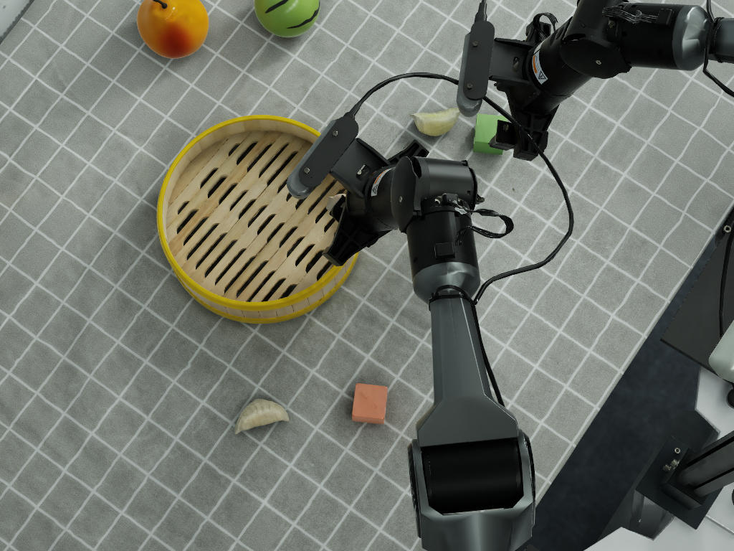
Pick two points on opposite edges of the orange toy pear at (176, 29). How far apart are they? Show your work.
True span ~ 7.8 cm
Edges: (138, 29), (208, 29)
Span in pixels = 208 - 138 = 70 px
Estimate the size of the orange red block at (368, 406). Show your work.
True span ~ 4.2 cm
Edges: (367, 422), (371, 384)
Span in pixels = sqrt((371 - 367)**2 + (422 - 384)**2) = 38 px
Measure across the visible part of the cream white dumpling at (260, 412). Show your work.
True span ~ 4.9 cm
Edges: (238, 418), (283, 407)
Span in pixels = sqrt((283 - 238)**2 + (418 - 407)**2) = 46 px
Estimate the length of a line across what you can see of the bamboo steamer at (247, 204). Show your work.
True span ~ 22.7 cm
Edges: (213, 126), (296, 317)
Span in pixels = sqrt((296 - 213)**2 + (317 - 126)**2) = 208 px
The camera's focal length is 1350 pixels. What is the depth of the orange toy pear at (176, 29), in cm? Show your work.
Depth = focal length * true span / span in pixels = 1350 * 7.8 / 70 = 150.4 cm
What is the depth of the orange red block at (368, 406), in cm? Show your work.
Depth = focal length * true span / span in pixels = 1350 * 4.2 / 38 = 149.2 cm
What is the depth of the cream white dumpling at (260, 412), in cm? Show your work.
Depth = focal length * true span / span in pixels = 1350 * 4.9 / 46 = 143.8 cm
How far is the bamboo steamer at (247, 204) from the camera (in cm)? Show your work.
Depth = focal length * true span / span in pixels = 1350 * 22.7 / 208 = 147.3 cm
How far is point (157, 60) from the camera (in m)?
1.553
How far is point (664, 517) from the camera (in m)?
1.532
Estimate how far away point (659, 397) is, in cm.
220.1
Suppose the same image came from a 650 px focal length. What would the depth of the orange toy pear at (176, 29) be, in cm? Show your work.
Depth = focal length * true span / span in pixels = 650 * 7.8 / 70 = 72.4 cm
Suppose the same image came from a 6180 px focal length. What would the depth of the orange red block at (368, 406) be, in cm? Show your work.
Depth = focal length * true span / span in pixels = 6180 * 4.2 / 38 = 683.1 cm
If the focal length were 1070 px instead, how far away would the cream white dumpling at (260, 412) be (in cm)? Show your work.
Depth = focal length * true span / span in pixels = 1070 * 4.9 / 46 = 114.0 cm
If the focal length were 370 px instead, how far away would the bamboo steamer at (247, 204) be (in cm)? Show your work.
Depth = focal length * true span / span in pixels = 370 * 22.7 / 208 = 40.4 cm
